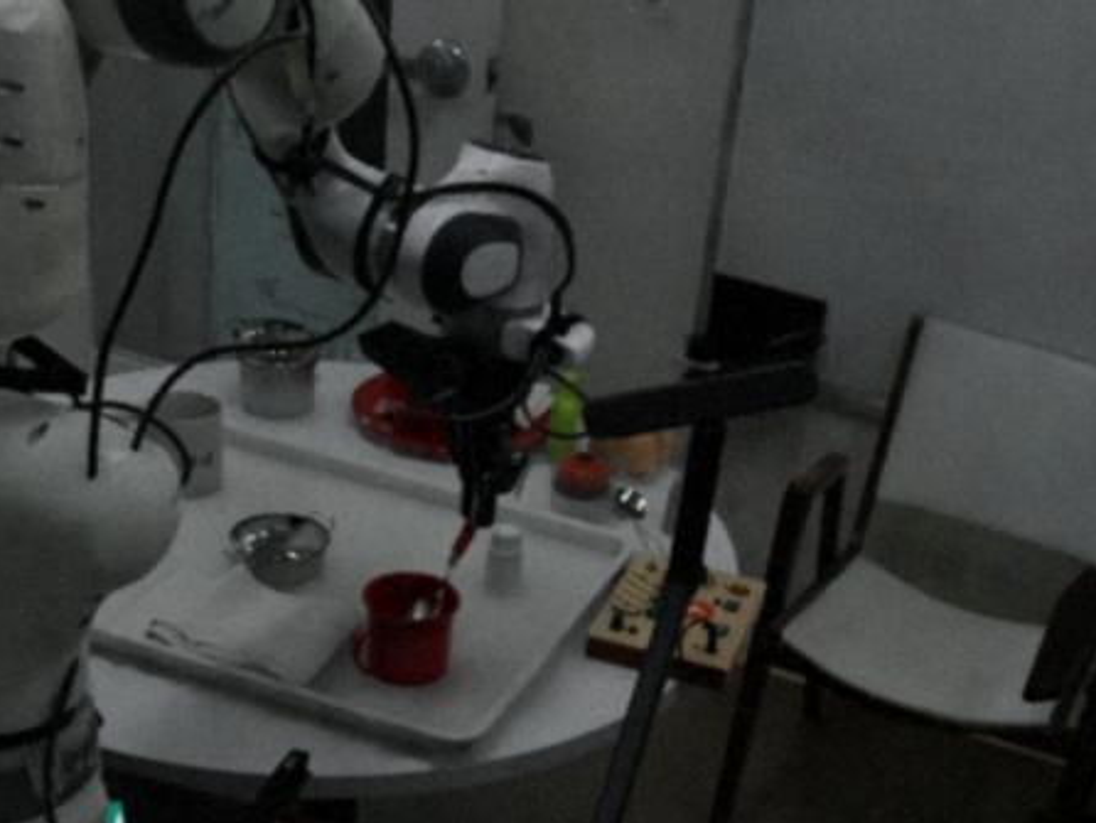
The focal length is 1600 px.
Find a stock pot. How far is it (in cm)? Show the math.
Pixel: (276, 396)
Edges: (238, 386), (314, 390)
Size in pixels = √((314 − 238)² + (390 − 386)²) = 76 px
Actual size ≈ 8.9 cm
Depth = focal length × actual size ÷ size in pixels = 1600 × 8.9 ÷ 76 = 187.4 cm
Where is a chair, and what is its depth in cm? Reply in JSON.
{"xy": [1016, 445], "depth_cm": 260.4}
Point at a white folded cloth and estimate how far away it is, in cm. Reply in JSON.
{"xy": [187, 600], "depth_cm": 152.6}
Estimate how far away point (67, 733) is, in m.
1.08
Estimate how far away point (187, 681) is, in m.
1.49
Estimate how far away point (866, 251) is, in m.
2.62
